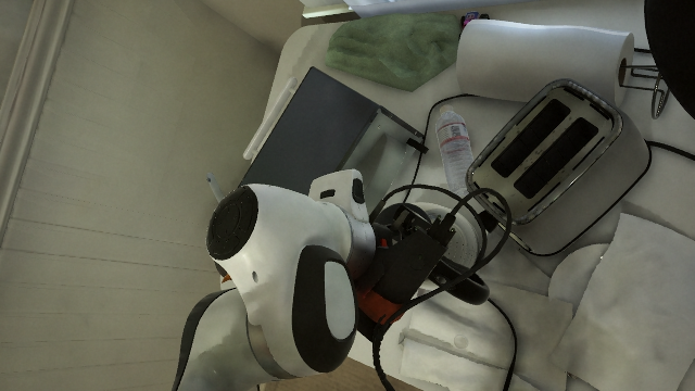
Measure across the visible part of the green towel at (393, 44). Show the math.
Real size ≈ 17.8 cm
Edges: (393, 13), (393, 87)
Size in pixels = 87 - 13 = 74 px
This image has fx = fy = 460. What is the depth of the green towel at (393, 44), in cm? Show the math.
Depth = focal length × real size / size in pixels = 460 × 17.8 / 74 = 110.6 cm
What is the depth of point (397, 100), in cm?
105.7
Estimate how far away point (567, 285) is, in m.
0.766
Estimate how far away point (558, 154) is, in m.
0.702
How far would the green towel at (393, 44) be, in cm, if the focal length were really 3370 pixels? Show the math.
Depth = focal length × real size / size in pixels = 3370 × 17.8 / 74 = 810.6 cm
